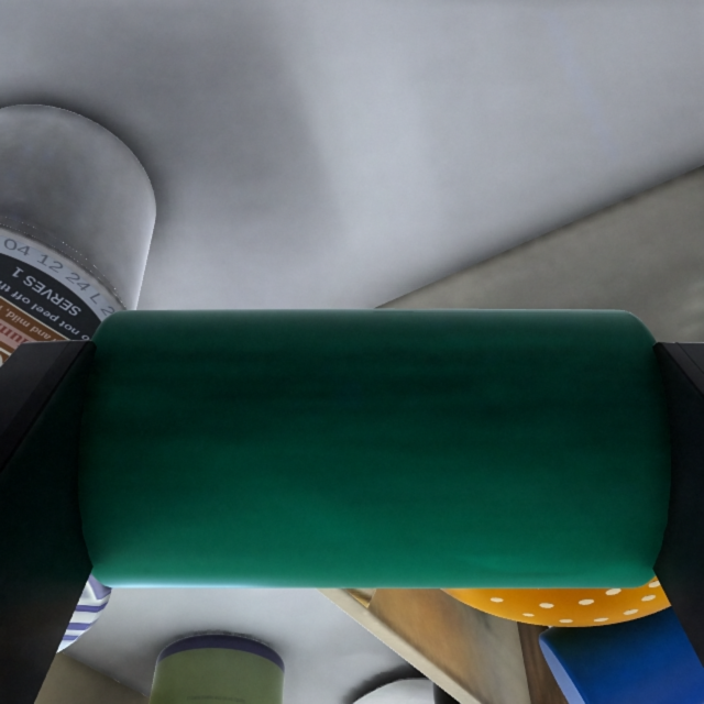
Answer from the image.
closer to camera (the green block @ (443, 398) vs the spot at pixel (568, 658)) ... the green block @ (443, 398)
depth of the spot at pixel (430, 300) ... 6.5 inches
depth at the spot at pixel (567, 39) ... 5.2 inches
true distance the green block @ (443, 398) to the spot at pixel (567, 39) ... 3.4 inches
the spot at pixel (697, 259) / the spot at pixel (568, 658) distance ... 3.6 inches
